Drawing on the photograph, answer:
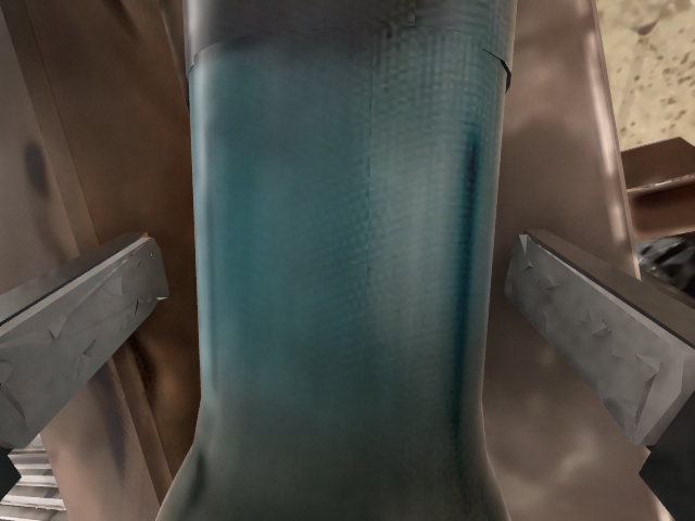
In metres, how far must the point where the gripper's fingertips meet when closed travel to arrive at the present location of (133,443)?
0.071

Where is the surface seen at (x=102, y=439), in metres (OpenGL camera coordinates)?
(-0.066, -0.048, -0.088)

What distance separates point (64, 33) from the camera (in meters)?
0.082

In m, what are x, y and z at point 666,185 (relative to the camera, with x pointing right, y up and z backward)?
(0.088, 0.021, -0.090)

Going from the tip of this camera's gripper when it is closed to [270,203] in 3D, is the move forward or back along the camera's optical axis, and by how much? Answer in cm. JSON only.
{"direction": "back", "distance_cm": 3.1}

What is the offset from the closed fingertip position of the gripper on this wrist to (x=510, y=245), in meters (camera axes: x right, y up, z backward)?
(0.047, 0.005, -0.015)

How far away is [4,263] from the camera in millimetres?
90

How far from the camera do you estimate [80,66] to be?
0.277 feet

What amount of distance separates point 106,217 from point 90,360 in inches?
1.80

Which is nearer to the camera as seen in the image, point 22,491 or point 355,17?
point 355,17

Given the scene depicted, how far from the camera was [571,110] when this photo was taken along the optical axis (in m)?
0.078

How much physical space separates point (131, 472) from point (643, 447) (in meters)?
0.134

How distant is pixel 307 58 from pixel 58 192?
0.075 metres

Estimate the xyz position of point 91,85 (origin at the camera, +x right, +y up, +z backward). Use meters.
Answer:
(-0.068, 0.046, -0.086)

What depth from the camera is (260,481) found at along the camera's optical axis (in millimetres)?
47

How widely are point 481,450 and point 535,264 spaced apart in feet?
0.115

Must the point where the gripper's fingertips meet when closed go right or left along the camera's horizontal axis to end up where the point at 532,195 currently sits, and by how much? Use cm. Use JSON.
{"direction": "right", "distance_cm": 5.0}

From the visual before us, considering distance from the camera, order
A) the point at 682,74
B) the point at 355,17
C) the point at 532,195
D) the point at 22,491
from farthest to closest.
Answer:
the point at 682,74
the point at 22,491
the point at 532,195
the point at 355,17

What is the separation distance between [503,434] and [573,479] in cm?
2.1

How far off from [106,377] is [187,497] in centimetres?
4.8

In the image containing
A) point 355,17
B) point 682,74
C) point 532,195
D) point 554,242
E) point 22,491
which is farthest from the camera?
point 682,74

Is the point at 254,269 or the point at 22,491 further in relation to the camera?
the point at 22,491

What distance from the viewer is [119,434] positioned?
0.085m

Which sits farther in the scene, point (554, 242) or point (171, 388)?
point (171, 388)

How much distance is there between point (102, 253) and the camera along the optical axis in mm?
61

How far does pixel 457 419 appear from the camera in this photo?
47 mm

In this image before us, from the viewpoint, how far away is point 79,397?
8.9 cm
